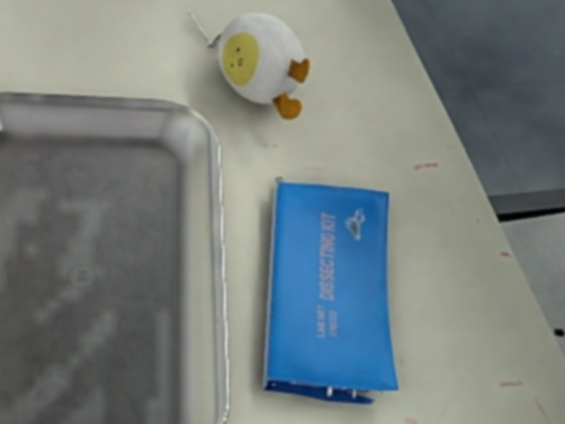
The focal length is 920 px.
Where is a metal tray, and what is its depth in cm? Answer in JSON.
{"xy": [68, 333], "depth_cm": 61.8}
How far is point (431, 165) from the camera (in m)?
0.734
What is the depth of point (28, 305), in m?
0.628
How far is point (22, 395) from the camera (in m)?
0.589
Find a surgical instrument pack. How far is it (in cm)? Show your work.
Position in the image: (342, 252)
Edge pixels: (268, 287), (387, 294)
Apparent size = sqrt((387 - 268)^2 + (294 - 287)^2) = 119 px
Physical size ≈ 8.7 cm
Distance from the camera = focal length * physical size / apparent size = 920 * 8.7 / 119 = 67.3 cm
